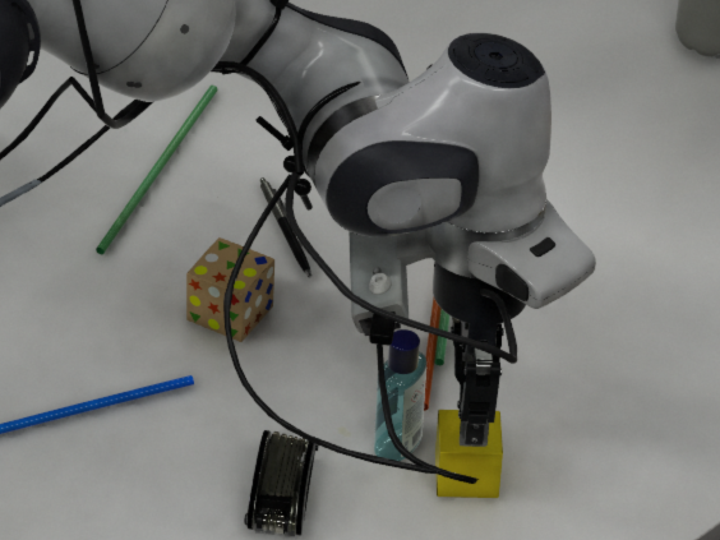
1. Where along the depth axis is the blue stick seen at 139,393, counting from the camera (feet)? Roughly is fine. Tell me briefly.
About 9 ft.
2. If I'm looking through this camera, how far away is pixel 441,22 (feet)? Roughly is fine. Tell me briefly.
Around 10 ft.
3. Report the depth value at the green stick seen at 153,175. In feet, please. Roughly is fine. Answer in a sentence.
It's about 9 ft away.
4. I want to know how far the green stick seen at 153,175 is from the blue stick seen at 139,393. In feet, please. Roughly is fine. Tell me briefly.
About 1 ft apart.
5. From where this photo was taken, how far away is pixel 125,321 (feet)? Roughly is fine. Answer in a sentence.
The depth is 9 ft.
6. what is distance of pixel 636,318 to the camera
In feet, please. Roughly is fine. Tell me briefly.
Estimated at 9 ft.
